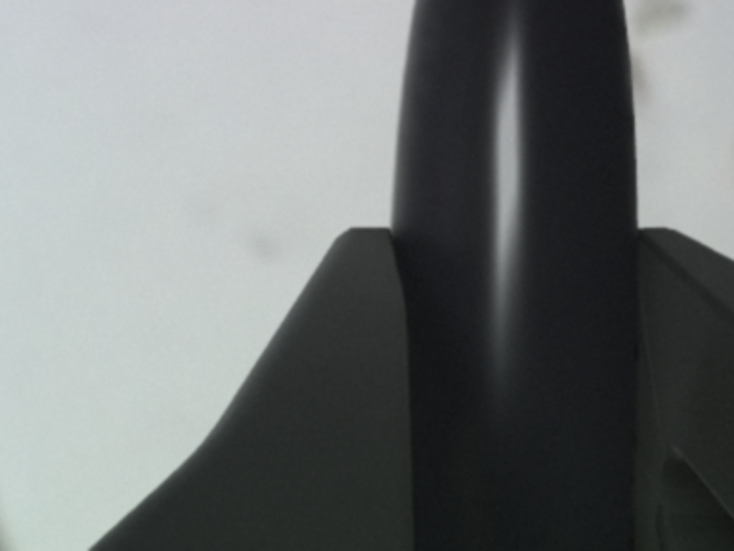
[request] Roughly how far is point <712, 530> from point <335, 274> in the actual scene?
(A) 0.052 metres
(B) 0.026 metres
(C) 0.101 metres
(D) 0.014 metres
[reply] (B) 0.026 metres
[request] How far off is point <589, 18> from whoever took this picture?
(A) 0.067 metres
(B) 0.035 metres
[reply] (A) 0.067 metres
[request] Distance of point <712, 530> from the lens?
(A) 0.067 metres
(B) 0.146 metres
[reply] (A) 0.067 metres
